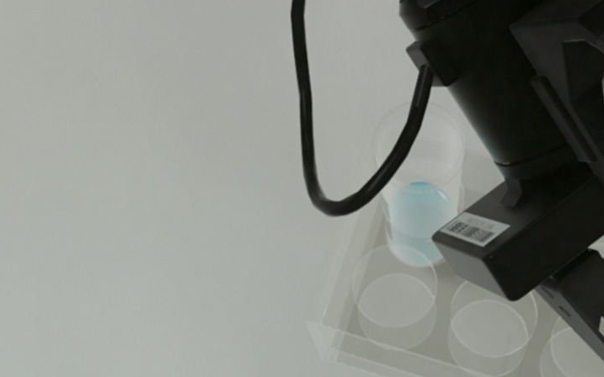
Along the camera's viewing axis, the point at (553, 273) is 12.2 inches out.
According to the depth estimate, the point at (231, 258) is 19.4 inches from the camera.
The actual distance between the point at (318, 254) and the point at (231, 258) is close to 1.5 inches.
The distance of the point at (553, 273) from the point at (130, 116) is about 10.4 inches.
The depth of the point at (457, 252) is 13.0 inches.
